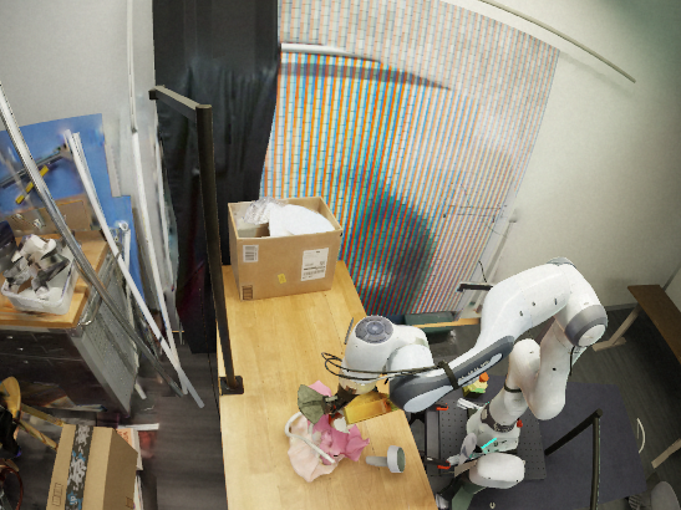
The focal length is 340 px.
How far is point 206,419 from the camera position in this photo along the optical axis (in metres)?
1.717

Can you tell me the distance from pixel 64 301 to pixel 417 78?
5.769ft

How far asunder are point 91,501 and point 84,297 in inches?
31.28

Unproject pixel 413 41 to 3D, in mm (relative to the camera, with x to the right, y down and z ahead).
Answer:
(355, -949, 1322)

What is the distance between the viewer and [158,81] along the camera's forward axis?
3.614 feet

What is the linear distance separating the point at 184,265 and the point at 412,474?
1.395 meters

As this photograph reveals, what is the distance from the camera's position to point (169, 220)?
5.416 ft

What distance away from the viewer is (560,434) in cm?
109.9

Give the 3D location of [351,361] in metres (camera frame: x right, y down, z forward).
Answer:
(0.025, 0.207, 0.651)

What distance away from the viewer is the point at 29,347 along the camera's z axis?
102.5cm

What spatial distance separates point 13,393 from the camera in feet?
2.669

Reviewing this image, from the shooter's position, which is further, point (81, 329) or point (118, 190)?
point (118, 190)

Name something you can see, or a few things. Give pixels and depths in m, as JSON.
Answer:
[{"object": "radish", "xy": [311, 413], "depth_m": 0.812}, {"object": "taped cardboard box", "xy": [91, 452], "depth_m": 0.761}, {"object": "pale pink cloth", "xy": [306, 467], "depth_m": 0.821}]

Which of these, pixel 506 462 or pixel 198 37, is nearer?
pixel 506 462

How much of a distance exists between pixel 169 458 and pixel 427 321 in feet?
6.514

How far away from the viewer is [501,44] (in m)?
1.376

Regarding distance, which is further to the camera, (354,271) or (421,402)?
(354,271)

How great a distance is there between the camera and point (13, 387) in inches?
32.72
